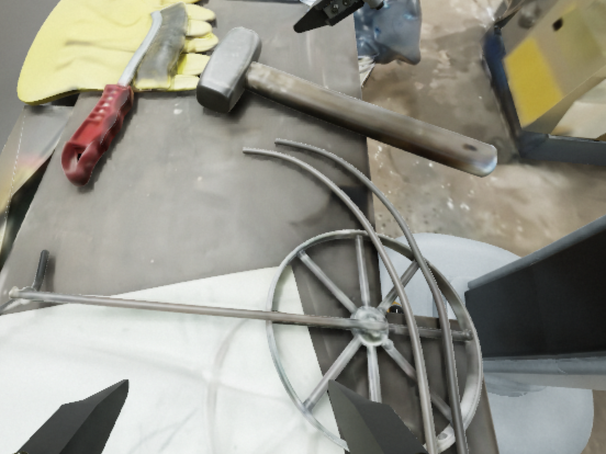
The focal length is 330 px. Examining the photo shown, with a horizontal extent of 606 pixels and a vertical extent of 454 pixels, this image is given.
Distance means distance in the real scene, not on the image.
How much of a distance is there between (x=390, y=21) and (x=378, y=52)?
12.2 cm

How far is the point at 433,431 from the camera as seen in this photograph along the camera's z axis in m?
0.25

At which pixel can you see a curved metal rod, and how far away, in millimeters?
[430, 431], 251 millimeters

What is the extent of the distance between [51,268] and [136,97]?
0.659 ft

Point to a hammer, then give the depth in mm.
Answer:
(214,89), 298 mm

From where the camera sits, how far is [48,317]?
23.4cm

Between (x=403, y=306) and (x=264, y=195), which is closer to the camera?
(x=403, y=306)

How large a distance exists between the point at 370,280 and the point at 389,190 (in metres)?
1.18

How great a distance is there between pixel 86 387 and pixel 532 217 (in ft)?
5.42

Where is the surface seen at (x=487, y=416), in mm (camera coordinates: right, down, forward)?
(121, 128, 288)

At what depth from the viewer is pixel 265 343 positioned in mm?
269

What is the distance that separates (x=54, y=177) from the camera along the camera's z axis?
0.27 metres

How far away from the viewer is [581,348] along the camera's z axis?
1.959ft

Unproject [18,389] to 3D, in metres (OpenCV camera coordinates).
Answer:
(-0.212, 0.118, 0.216)

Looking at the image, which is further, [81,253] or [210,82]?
[210,82]

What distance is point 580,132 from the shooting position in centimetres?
112.8

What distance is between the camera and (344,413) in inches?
5.47

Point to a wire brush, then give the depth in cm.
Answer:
(92,136), 27.7 cm

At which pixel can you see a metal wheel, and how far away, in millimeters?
(372,336), 272 millimeters

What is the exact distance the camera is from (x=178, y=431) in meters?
0.24

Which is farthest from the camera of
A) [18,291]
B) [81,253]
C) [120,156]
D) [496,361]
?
[496,361]
